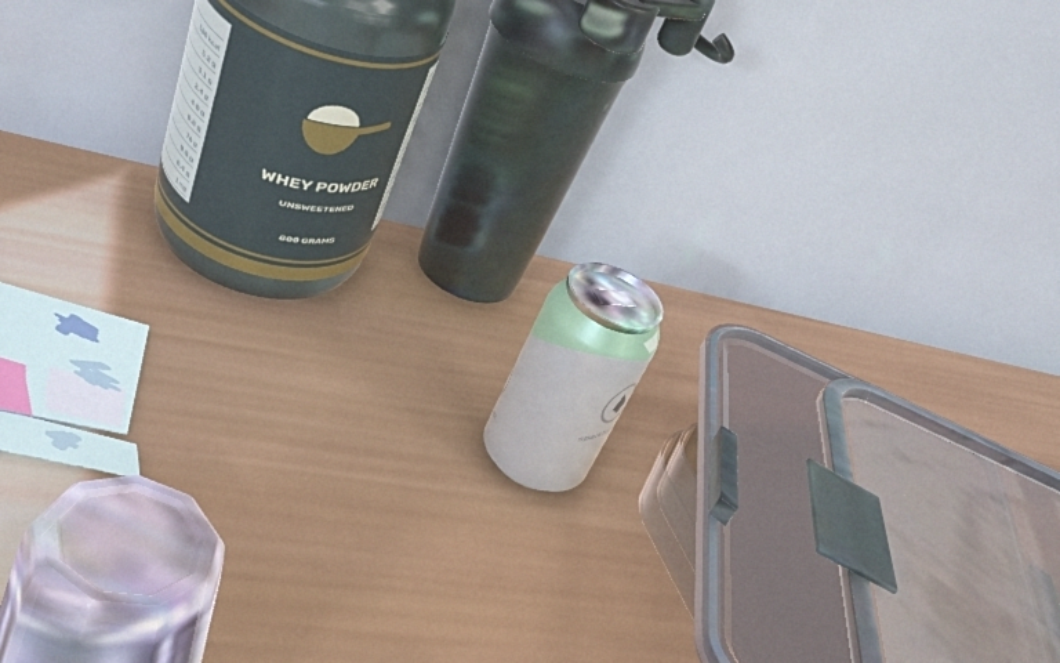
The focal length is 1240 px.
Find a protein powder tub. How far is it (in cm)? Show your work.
Position in the image: (286, 112)
Endpoints: (171, 107), (401, 158)
Size in pixels = sqrt((401 - 171)^2 + (158 - 107)^2) = 236 px
Physical size: about 12.9 cm
Distance from the camera = focal length * physical size / size in pixels = 1240 * 12.9 / 236 = 67.8 cm
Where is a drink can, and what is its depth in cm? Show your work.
Position in the image: (605, 325)
Endpoints: (520, 484), (626, 272)
Size in pixels = sqrt((626 - 520)^2 + (484 - 272)^2) = 237 px
Physical size: about 12.8 cm
Distance from the camera = focal length * physical size / size in pixels = 1240 * 12.8 / 237 = 67.0 cm
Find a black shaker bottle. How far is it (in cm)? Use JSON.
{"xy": [503, 167], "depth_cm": 73.8}
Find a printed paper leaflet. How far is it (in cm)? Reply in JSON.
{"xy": [58, 366], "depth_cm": 62.5}
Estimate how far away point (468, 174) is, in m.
0.752
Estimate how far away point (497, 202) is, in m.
0.752
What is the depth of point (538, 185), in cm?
74.7
